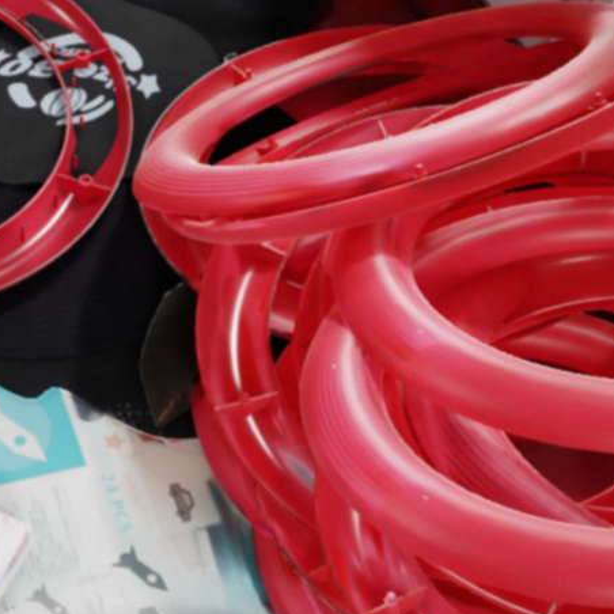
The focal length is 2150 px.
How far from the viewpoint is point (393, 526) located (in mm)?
950

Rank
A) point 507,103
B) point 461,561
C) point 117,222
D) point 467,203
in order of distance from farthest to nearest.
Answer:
point 117,222 → point 467,203 → point 507,103 → point 461,561

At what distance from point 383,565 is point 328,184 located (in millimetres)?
198

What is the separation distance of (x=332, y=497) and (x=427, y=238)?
0.15 m

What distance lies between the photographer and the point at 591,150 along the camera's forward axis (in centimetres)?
117.7

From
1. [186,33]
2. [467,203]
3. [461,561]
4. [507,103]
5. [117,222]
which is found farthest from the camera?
[186,33]

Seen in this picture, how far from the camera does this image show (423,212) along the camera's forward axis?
1118 mm

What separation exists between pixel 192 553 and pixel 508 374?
25.6cm

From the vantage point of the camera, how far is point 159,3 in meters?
1.40

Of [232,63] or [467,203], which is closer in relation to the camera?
[467,203]

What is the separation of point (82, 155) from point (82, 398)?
173 millimetres

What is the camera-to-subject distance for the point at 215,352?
3.801ft

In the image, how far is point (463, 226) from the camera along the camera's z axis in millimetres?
1118

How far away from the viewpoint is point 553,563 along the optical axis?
0.92 m

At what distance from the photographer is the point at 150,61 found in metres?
1.36

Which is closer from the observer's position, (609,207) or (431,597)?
(431,597)

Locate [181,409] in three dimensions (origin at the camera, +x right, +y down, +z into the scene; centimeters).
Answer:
(-7.1, 5.8, 120.4)

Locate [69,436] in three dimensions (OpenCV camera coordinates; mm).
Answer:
(-132, 72, 1194)

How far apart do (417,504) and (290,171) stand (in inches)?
9.08

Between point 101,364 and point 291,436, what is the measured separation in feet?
0.48

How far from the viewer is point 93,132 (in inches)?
51.81

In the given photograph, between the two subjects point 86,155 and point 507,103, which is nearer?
point 507,103

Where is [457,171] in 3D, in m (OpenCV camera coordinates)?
(0.073, -0.066, 1.054)
